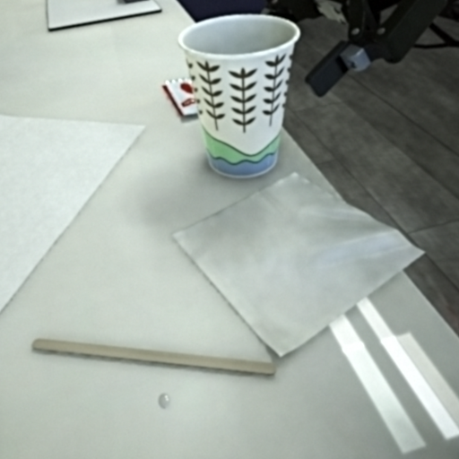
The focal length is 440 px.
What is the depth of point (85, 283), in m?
0.29
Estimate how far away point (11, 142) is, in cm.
45.2
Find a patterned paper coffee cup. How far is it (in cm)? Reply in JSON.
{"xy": [247, 141], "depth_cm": 34.6}
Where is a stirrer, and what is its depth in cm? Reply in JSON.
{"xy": [192, 361], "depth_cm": 24.0}
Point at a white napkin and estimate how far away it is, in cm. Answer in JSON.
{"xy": [0, 170], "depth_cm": 41.1}
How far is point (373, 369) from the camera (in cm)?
23.0
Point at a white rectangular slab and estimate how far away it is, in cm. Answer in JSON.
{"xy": [74, 4], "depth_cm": 86.9}
